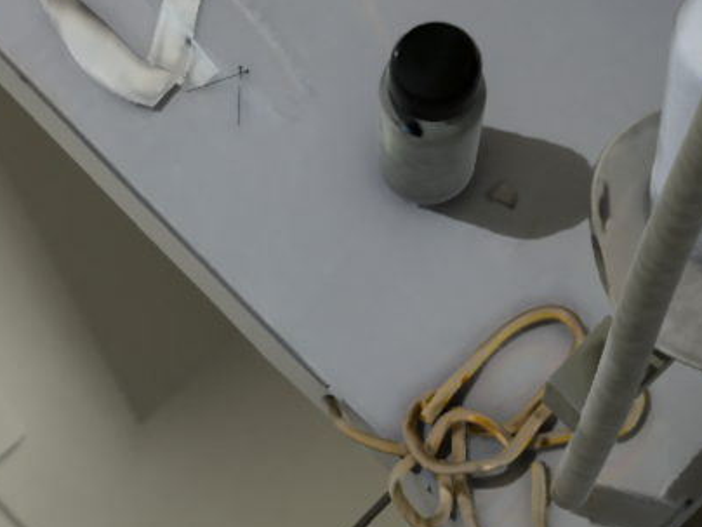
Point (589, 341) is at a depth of 1.2 m.
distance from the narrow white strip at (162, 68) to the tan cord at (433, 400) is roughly 0.2 m
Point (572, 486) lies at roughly 1.3 m from the camera.
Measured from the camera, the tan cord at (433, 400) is 1.3 m away.
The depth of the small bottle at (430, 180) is 1.3 m.
